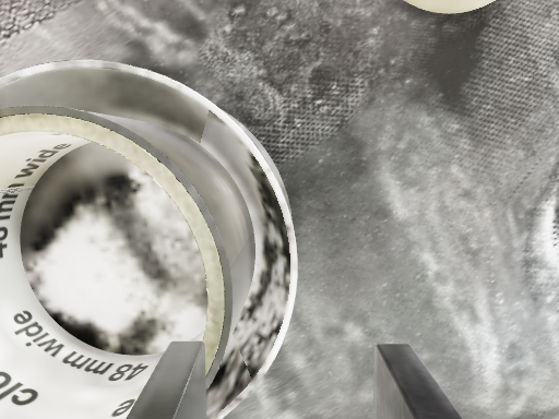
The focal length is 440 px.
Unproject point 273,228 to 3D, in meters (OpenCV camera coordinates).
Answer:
(-0.002, 0.006, 0.135)

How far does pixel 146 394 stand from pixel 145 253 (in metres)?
0.090

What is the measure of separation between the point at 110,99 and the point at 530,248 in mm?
176

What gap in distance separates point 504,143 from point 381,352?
0.446 feet

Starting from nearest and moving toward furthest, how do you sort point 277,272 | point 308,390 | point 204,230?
1. point 204,230
2. point 277,272
3. point 308,390

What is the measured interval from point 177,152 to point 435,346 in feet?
0.487

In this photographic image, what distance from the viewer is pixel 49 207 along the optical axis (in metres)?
0.152

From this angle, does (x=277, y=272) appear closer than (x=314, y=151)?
Yes

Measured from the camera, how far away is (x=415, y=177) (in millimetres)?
187

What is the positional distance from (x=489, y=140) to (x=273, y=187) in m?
0.110

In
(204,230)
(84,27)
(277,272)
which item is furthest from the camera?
(84,27)

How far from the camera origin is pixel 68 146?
0.461 feet

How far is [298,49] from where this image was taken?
180mm

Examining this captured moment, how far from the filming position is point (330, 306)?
0.637 ft

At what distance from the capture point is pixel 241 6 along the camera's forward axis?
0.178 meters

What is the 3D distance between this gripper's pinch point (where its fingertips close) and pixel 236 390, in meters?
0.049

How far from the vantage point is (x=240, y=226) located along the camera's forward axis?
0.414 ft

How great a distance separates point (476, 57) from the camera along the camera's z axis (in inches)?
7.11

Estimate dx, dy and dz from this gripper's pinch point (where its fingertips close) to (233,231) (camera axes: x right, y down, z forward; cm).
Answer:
(-1.4, -3.1, 2.1)

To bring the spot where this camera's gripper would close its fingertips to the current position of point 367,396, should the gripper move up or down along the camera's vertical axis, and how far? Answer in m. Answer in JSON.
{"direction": "down", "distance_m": 0.047}

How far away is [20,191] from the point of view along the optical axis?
0.470 feet

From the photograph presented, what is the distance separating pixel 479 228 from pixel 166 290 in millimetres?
132

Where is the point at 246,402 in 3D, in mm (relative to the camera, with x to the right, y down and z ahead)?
(-15, 87, 200)

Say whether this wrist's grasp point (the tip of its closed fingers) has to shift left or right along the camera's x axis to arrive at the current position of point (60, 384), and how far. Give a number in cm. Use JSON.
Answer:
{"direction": "left", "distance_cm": 6.7}

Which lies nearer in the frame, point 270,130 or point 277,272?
point 277,272

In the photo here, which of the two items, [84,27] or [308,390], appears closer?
[84,27]

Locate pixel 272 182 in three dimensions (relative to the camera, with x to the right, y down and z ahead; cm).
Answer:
(-0.2, -0.8, 12.5)
